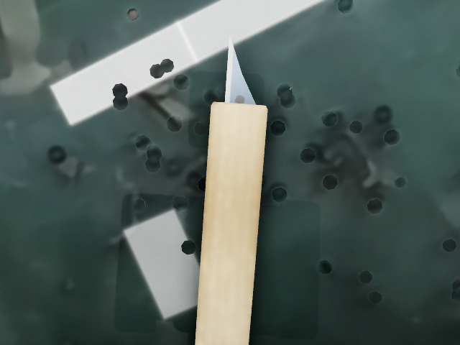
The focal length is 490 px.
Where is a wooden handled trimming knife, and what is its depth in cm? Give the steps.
Position in the image: (233, 298)
Endpoints: (205, 188), (260, 192)
Span in pixels = sqrt((260 - 205)^2 + (192 - 188)^2) = 55 px
True span ≈ 1.5 cm
Depth = focal length * true span / span in pixels = 490 * 1.5 / 55 = 13.4 cm
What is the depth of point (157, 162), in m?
0.138
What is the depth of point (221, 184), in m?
0.132
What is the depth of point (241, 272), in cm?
13.5
